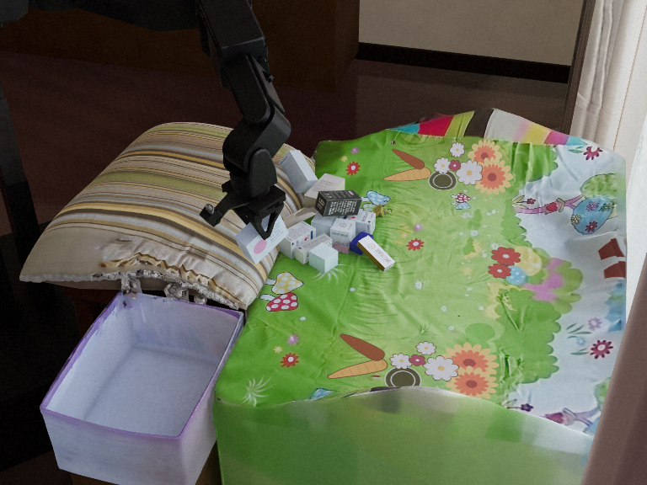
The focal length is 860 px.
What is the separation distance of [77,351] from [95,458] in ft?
0.62

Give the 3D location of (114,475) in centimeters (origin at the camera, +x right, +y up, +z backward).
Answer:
(-34.2, -38.3, -142.0)

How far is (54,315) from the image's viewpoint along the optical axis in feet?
6.86

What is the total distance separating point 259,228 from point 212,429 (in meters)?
0.35

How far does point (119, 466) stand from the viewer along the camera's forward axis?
1399 millimetres

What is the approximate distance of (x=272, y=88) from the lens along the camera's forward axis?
146.8 cm

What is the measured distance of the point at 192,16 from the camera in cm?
159.7

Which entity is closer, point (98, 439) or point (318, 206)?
point (98, 439)

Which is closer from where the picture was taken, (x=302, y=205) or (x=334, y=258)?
(x=334, y=258)

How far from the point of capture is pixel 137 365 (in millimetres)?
1648

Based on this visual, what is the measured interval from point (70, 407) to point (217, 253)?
0.37 m

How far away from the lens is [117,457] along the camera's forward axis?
54.49 inches

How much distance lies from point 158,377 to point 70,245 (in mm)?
296

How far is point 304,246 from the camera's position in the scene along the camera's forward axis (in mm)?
1684

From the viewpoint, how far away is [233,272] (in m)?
1.59

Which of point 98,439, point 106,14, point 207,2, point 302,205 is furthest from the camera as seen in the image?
point 302,205

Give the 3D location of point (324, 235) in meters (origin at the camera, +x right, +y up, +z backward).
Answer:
(0.002, 0.014, -1.712)
